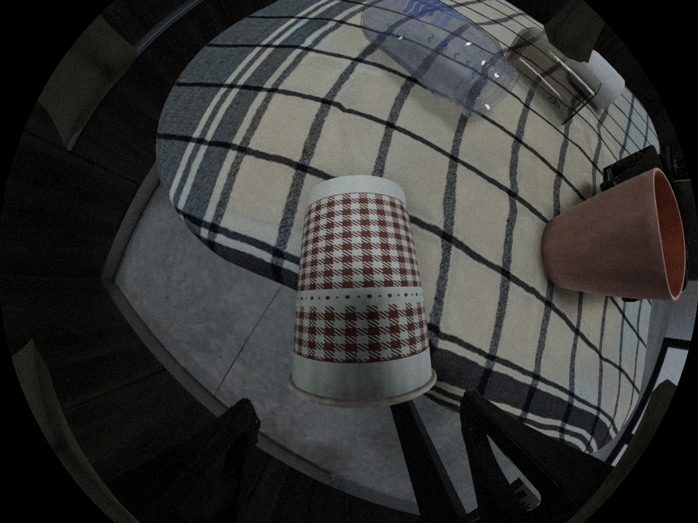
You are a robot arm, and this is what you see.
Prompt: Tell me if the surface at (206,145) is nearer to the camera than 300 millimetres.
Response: yes

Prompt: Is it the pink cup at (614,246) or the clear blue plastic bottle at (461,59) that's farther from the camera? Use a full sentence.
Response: Of the pink cup at (614,246) and the clear blue plastic bottle at (461,59), the one sitting further away is the clear blue plastic bottle.

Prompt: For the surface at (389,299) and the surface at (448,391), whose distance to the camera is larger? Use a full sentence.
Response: Of the surface at (389,299) and the surface at (448,391), the camera is farther from the surface at (448,391).

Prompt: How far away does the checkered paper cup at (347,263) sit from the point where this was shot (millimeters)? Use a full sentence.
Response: The camera sees the checkered paper cup at (347,263) at a depth of 91 millimetres.

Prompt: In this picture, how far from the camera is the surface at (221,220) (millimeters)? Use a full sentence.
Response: The surface at (221,220) sits 153 millimetres from the camera.

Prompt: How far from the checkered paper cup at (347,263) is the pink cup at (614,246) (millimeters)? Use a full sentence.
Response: The Euclidean distance from the pink cup at (614,246) to the checkered paper cup at (347,263) measures 142 millimetres.

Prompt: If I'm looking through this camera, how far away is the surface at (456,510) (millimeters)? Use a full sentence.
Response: The surface at (456,510) has a depth from the camera of 155 millimetres.

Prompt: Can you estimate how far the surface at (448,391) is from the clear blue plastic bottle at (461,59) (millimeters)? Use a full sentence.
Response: The straight-line distance between the clear blue plastic bottle at (461,59) and the surface at (448,391) is 219 millimetres.

